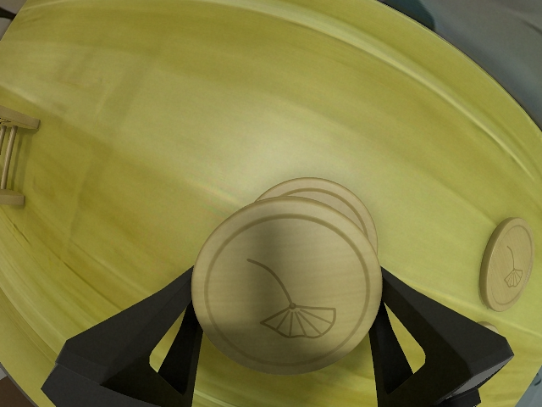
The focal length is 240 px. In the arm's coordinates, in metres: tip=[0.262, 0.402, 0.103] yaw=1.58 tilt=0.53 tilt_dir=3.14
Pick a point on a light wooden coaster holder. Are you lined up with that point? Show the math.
Light wooden coaster holder: pixel (25, 119)
Going straight down, the gripper lands at: (286, 270)
Gap right in the image ≈ -0.216 m
Gap up in the image ≈ 0.103 m
Image right, in the arm's axes = (cos(yaw), sin(yaw)) = (cos(1.58), sin(1.58)) = (-0.009, 1.000)
Image up, in the arm's axes = (-sin(yaw), cos(yaw)) = (-1.000, -0.009)
Move = gap right * image right + gap up * image up = -0.216 * (-0.009, 1.000) + 0.103 * (-1.000, -0.009) = (-0.101, -0.217) m
New position = tip + move = (0.262, 0.402) + (-0.101, -0.217) = (0.161, 0.185) m
Distance to move = sqrt((-0.101)^2 + (-0.217)^2) = 0.239 m
Lined up (within 0.02 m)? 0.239 >= 0.02, so no
